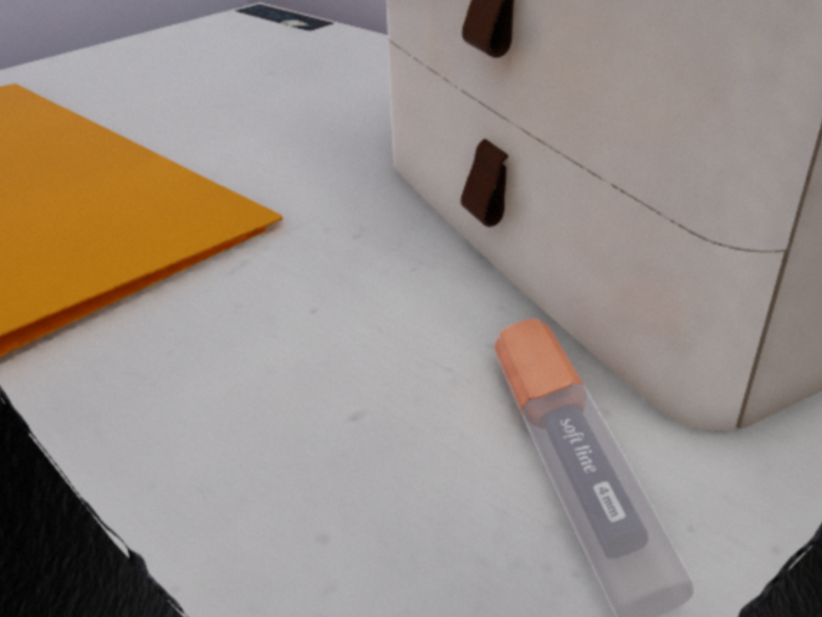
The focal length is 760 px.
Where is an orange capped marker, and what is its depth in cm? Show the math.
Pixel: (571, 436)
Edges: (551, 393), (662, 614)
Span in pixels = sqrt((662 - 551)**2 + (614 - 393)**2) = 247 px
True span ~ 8.0 cm
Distance = focal length * true span / span in pixels = 760 * 8.0 / 247 = 24.6 cm
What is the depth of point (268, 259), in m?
0.374
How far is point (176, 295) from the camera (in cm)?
34.9
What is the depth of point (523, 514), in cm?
24.7
